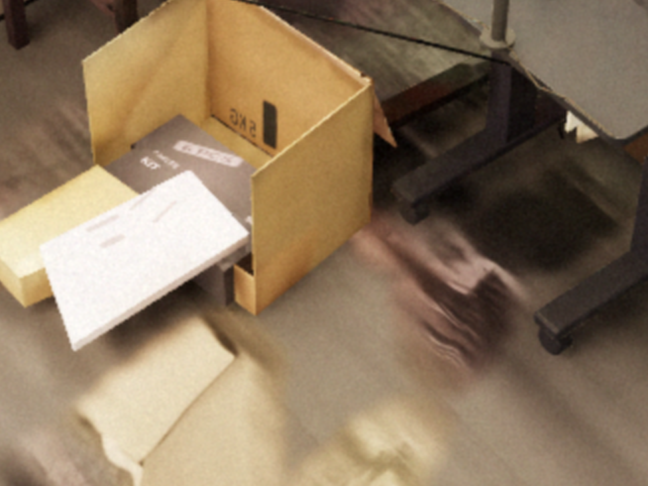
**Question:** Tell me the distance between the camera and point [559, 475]. [m]
**Answer:** 3.64 meters

**Question:** I'm wondering how far point [4, 393] is from the open cardboard carton at [324, 108]. [m]
**Answer:** 0.84 meters

**Question:** camera to the open cardboard carton at [324, 108] distance pls
[m]
**Answer:** 3.93 meters

**Question:** What depth does the camera see point [553, 252] at (m)?
**Answer:** 4.00 meters

**Question:** For this image, determine the depth of point [496, 233]. [m]
**Answer:** 4.03 meters

**Question:** What is the Euclidean distance between point [52, 459] and point [496, 233] (m)?
**Answer:** 1.03 meters

